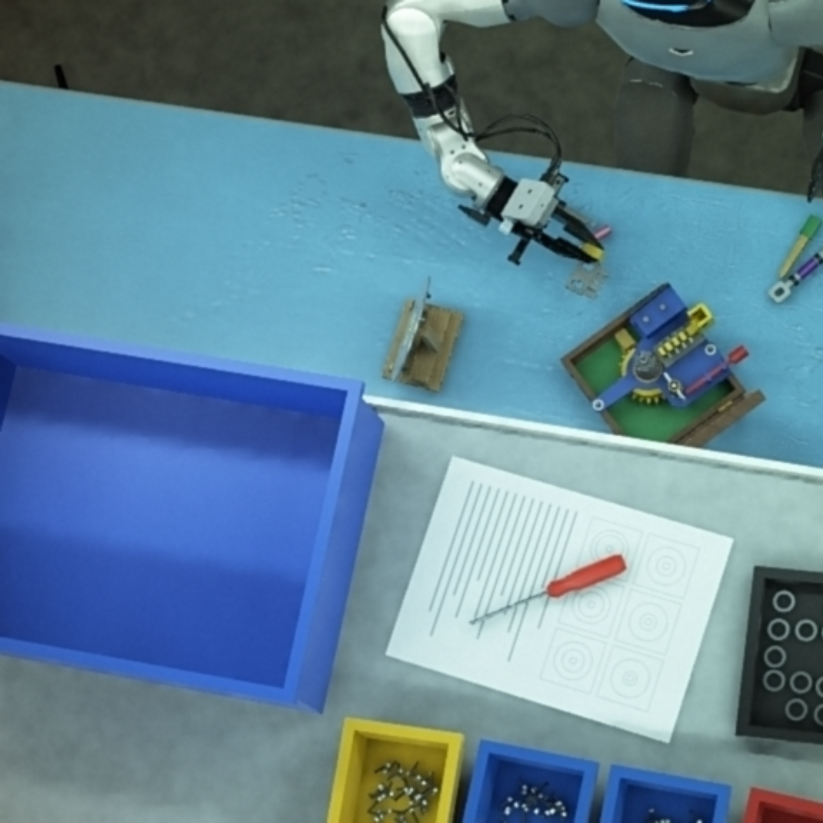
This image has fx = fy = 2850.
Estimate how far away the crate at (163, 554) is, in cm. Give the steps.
Actual size ≈ 32.1 cm
Edges: (143, 681), (195, 354)
Apparent size = √((195 − 143)² + (681 − 354)²) = 331 px
Distance from the camera = focal length × actual size / apparent size = 2850 × 32.1 / 331 = 276.4 cm
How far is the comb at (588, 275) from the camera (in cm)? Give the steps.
Actual size ≈ 5.7 cm
Edges: (580, 294), (601, 250)
Apparent size = √((601 − 580)² + (294 − 250)²) = 49 px
Distance from the camera = focal length × actual size / apparent size = 2850 × 5.7 / 49 = 331.5 cm
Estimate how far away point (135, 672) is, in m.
2.703
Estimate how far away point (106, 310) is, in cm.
346.0
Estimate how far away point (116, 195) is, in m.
3.494
